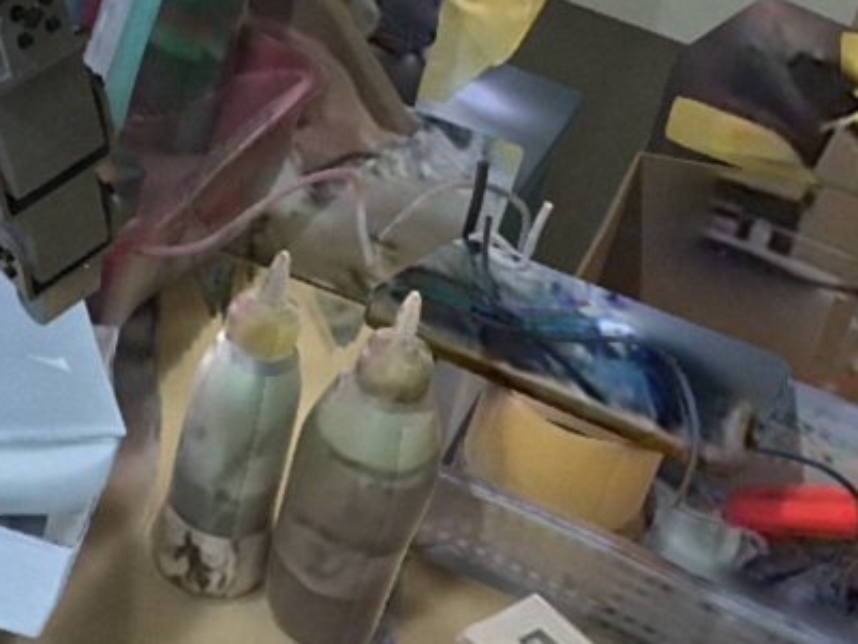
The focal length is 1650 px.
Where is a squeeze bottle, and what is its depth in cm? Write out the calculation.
Pixel: (232, 555)
Opposite edges: (175, 457), (282, 477)
Size in pixels = sqrt((282 - 175)^2 + (477 - 457)^2) = 109 px
Physical size: about 4.2 cm
Depth = focal length * physical size / size in pixels = 1650 * 4.2 / 109 = 63.6 cm
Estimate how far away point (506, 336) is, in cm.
69.6
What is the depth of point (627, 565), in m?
0.643
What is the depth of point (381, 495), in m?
0.595
